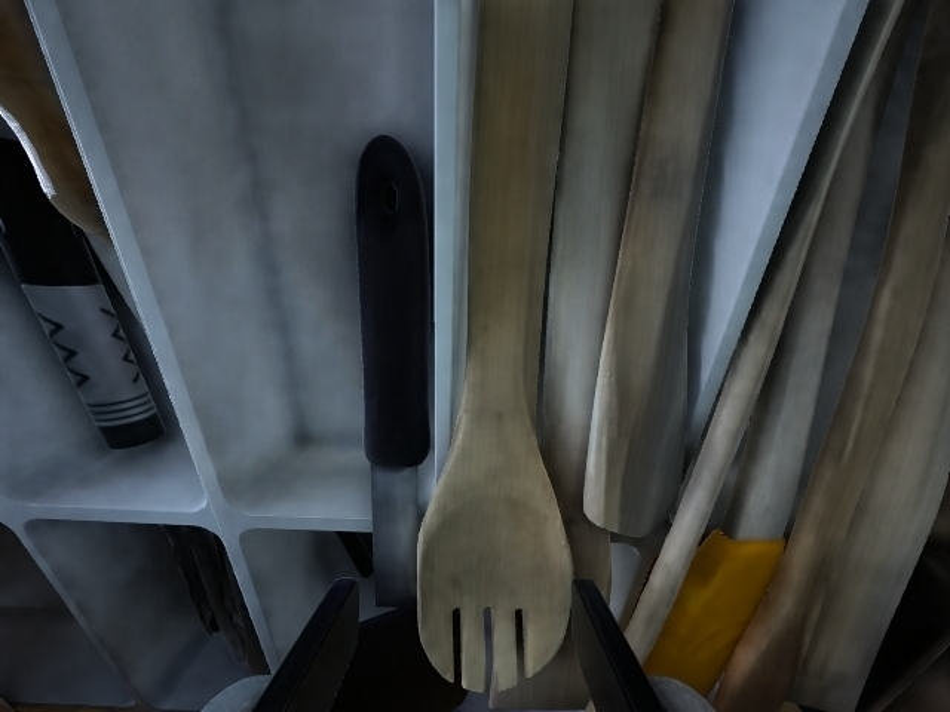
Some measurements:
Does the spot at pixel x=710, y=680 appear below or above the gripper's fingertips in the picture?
Below
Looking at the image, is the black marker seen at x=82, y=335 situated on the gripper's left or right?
left
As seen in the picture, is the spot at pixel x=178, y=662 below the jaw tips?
Yep
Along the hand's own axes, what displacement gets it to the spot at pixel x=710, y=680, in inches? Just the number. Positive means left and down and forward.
-4.1, 2.3, 0.9
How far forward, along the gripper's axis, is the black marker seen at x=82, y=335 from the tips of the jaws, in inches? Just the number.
0.9
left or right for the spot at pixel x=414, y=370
left
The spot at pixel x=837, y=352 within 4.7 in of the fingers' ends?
Nope
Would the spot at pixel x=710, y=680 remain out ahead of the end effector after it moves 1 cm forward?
Yep
